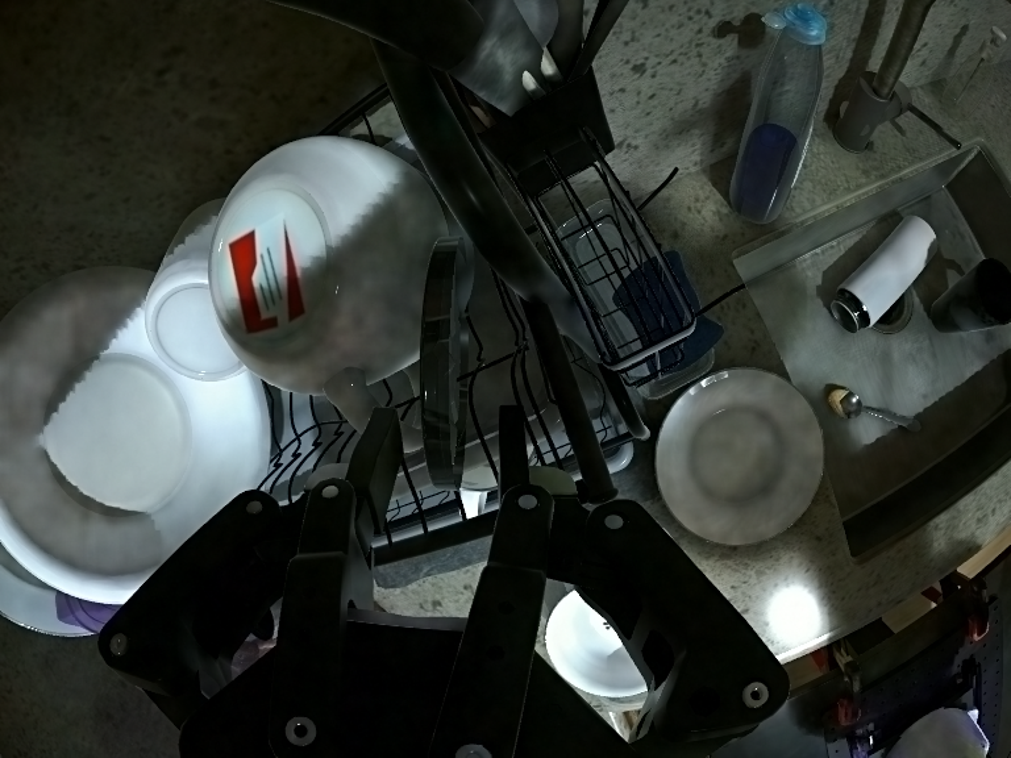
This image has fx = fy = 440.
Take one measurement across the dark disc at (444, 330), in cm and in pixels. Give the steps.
Actual size ≈ 9.1 cm
Edge pixels: (444, 237), (444, 490)
Size in pixels = 490 − 237 = 253 px
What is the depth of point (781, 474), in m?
0.400
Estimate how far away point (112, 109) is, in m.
0.145
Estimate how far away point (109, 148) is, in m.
0.165
